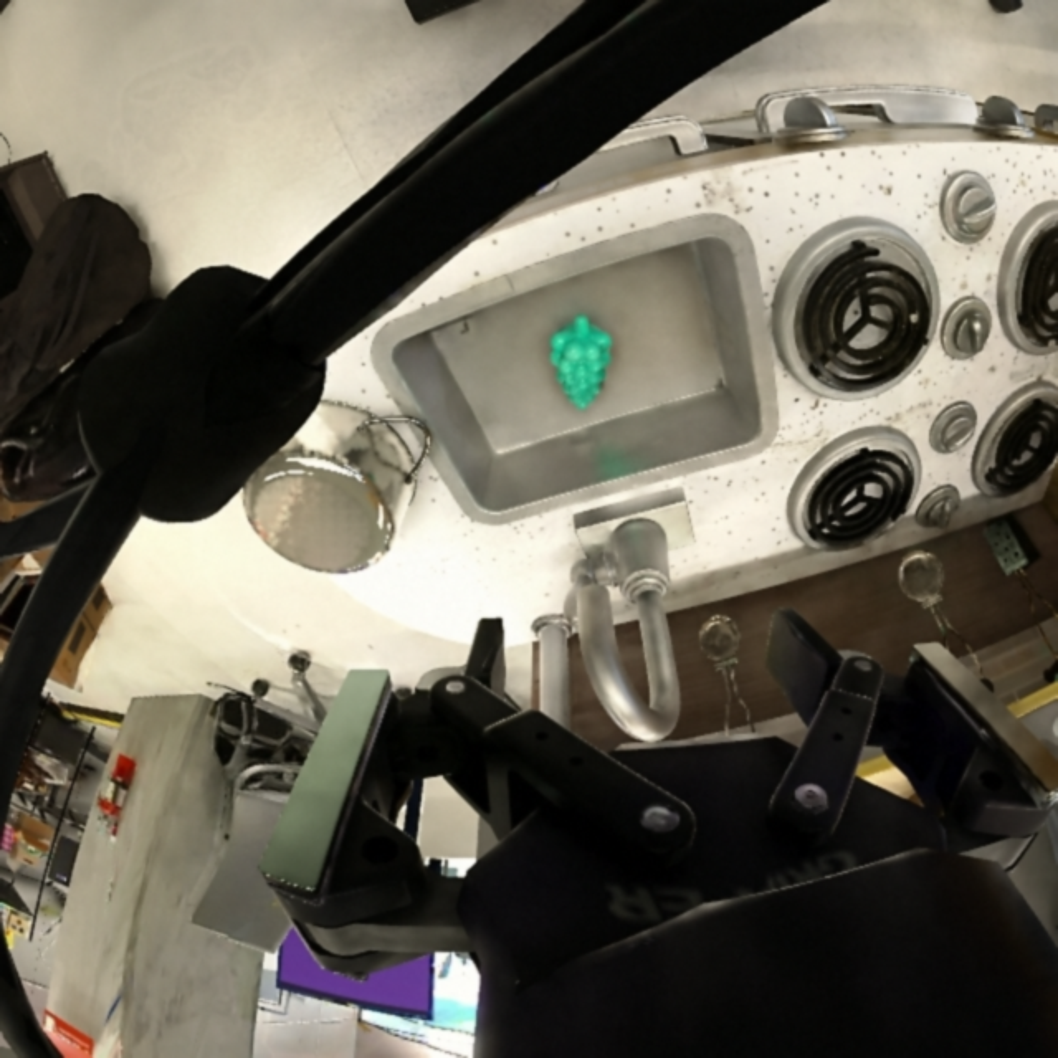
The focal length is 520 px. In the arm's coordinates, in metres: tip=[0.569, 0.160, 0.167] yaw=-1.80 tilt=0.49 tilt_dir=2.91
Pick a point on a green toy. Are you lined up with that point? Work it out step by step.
Green toy: at (574, 361)
Going straight down, the gripper lands at: (586, 328)
Error right in the picture ~ -0.010 m
Error up in the picture ~ -0.020 m
Picture right, in the arm's axes = (cos(yaw), sin(yaw)) = (cos(-1.80), sin(-1.80)) = (-0.227, -0.974)
Picture up, in the arm's axes = (-sin(yaw), cos(yaw)) = (0.974, -0.227)
Move = error right * picture right + error up * picture up = -0.010 * (-0.227, -0.974) + (-0.020) * (0.974, -0.227) = (-0.017, 0.014) m
Goal = tip + move = (0.569, 0.160) + (-0.017, 0.014) = (0.552, 0.174) m
Length of the move = sqrt((-0.017)**2 + 0.014**2) = 0.022 m
Lined up (within 0.02 m)? 0.022 >= 0.02, so no
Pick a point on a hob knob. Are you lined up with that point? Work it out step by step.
Hob knob: at (969, 336)
Going straight down, the gripper lands at: (586, 328)
Error right in the picture ~ 0.286 m
Error up in the picture ~ 0.045 m
Picture right, in the arm's axes = (cos(yaw), sin(yaw)) = (cos(-1.80), sin(-1.80)) = (-0.227, -0.974)
Picture up, in the arm's axes = (-sin(yaw), cos(yaw)) = (0.974, -0.227)
Move = error right * picture right + error up * picture up = 0.286 * (-0.227, -0.974) + 0.045 * (0.974, -0.227) = (-0.021, -0.289) m
Goal = tip + move = (0.569, 0.160) + (-0.021, -0.289) = (0.548, -0.129) m
Length of the move = sqrt((-0.021)**2 + (-0.289)**2) = 0.290 m
Lined up (within 0.02 m)? 0.290 >= 0.02, so no
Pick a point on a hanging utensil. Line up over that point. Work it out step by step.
Hanging utensil: at (714, 630)
Going straight down, the gripper lands at: (586, 328)
Error right in the picture ~ 0.109 m
Error up in the picture ~ -0.212 m
Picture right, in the arm's axes = (cos(yaw), sin(yaw)) = (cos(-1.80), sin(-1.80)) = (-0.227, -0.974)
Picture up, in the arm's axes = (-sin(yaw), cos(yaw)) = (0.974, -0.227)
Move = error right * picture right + error up * picture up = 0.109 * (-0.227, -0.974) + (-0.212) * (0.974, -0.227) = (-0.231, -0.058) m
Goal = tip + move = (0.569, 0.160) + (-0.231, -0.058) = (0.338, 0.102) m
Length of the move = sqrt((-0.231)**2 + (-0.058)**2) = 0.238 m
Lined up before the move (within 0.02 m)? 0.238 >= 0.02, so no
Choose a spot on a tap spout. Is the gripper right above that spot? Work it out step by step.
Tap spout: at (658, 645)
Going straight down, the gripper lands at: (586, 328)
Error right in the picture ~ 0.042 m
Error up in the picture ~ -0.145 m
Picture right, in the arm's axes = (cos(yaw), sin(yaw)) = (cos(-1.80), sin(-1.80)) = (-0.227, -0.974)
Picture up, in the arm's axes = (-sin(yaw), cos(yaw)) = (0.974, -0.227)
Move = error right * picture right + error up * picture up = 0.042 * (-0.227, -0.974) + (-0.145) * (0.974, -0.227) = (-0.151, -0.008) m
Goal = tip + move = (0.569, 0.160) + (-0.151, -0.008) = (0.418, 0.152) m
Length of the move = sqrt((-0.151)**2 + (-0.008)**2) = 0.151 m
Lined up (within 0.02 m)? 0.151 >= 0.02, so no
